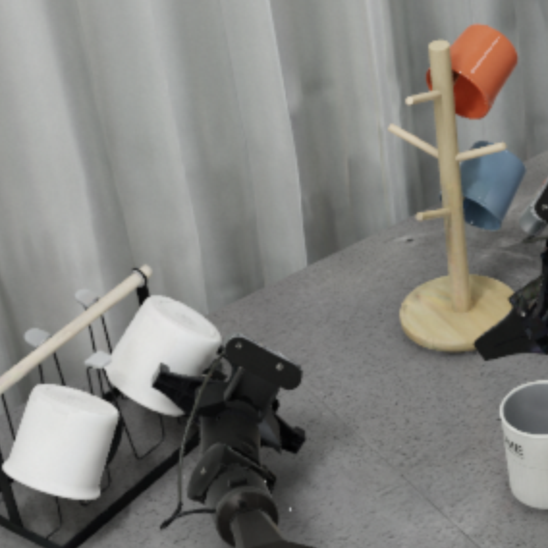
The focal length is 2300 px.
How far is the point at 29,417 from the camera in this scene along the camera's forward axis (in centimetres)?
217.3

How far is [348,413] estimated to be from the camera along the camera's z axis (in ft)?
7.701

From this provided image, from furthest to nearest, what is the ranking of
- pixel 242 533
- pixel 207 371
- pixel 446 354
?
pixel 446 354 > pixel 207 371 > pixel 242 533

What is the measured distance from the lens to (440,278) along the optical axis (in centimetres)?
248.6

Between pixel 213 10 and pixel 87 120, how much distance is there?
17.2cm

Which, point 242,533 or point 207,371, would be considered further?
point 207,371

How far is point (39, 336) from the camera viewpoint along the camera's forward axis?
7.427ft

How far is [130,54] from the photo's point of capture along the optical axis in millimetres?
2357

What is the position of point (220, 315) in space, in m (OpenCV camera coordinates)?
(-0.058, 0.045, 2.516)

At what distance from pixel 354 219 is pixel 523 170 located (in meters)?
0.319

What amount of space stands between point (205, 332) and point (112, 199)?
22.7 centimetres

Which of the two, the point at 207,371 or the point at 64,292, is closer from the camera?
the point at 207,371

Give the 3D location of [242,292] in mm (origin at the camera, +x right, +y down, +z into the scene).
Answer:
(-36, 21, 2584)

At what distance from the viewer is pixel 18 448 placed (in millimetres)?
2179

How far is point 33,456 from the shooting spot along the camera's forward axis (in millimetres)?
2164

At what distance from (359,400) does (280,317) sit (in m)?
0.178

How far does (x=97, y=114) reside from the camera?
2.366 meters
